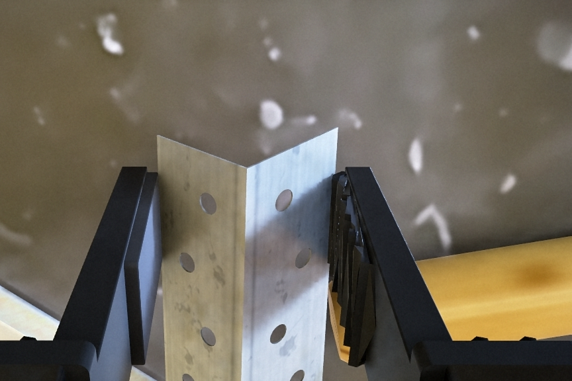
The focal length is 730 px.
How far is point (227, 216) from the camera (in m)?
0.178
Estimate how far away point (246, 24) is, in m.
0.212
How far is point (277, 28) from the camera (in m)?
0.212
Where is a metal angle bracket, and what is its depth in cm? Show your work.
Location: (225, 293)
Endpoints: (162, 253), (327, 253)
Apparent span = 327 − 162 = 165 px
Real span ≈ 4.5 cm
Depth = focal length × real span ÷ apparent span = 730 × 4.5 ÷ 165 = 19.9 cm
